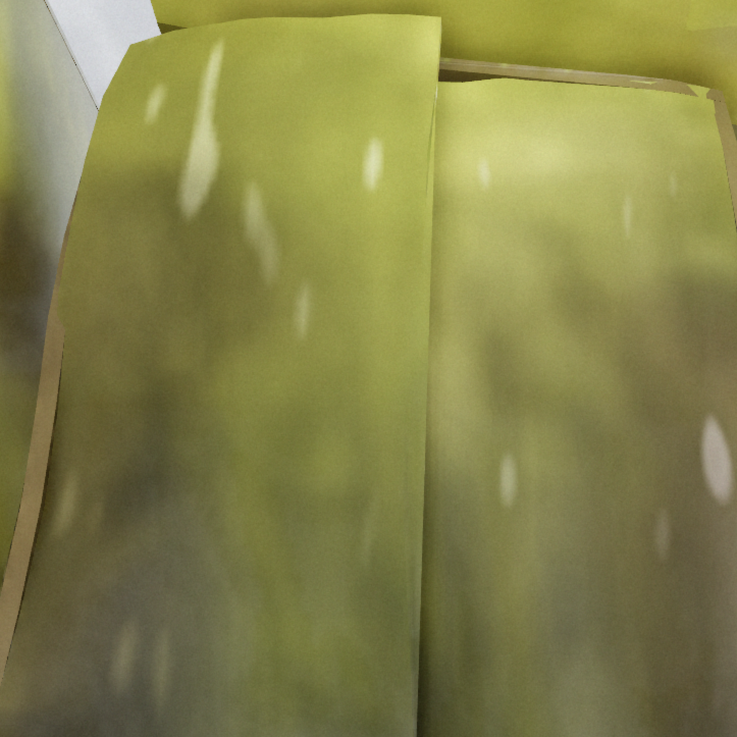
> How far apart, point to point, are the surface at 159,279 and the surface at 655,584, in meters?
0.069 m
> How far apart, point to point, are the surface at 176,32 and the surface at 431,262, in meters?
0.053 m
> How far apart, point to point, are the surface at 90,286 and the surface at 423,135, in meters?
0.047 m
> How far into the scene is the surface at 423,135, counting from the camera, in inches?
4.7 in
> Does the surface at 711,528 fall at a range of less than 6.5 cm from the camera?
no
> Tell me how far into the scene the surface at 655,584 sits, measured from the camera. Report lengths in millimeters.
98 mm
